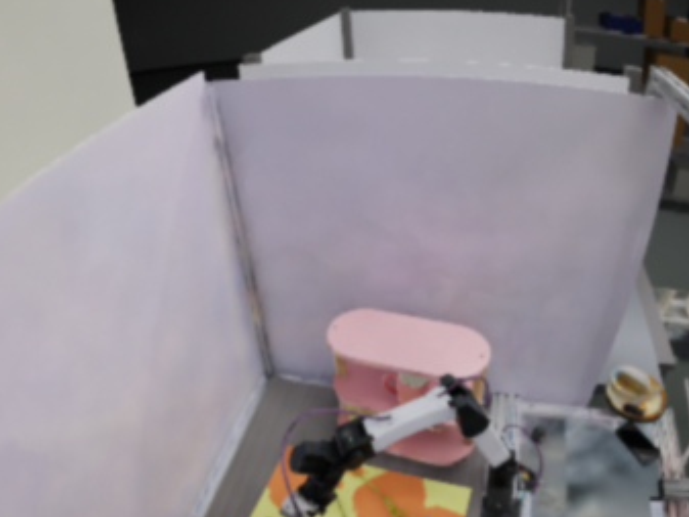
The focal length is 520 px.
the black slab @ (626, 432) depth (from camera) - 1.32 m
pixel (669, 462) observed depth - 1.23 m
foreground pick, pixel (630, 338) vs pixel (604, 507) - pixel (604, 507)
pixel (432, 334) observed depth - 1.24 m
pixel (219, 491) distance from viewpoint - 1.29 m
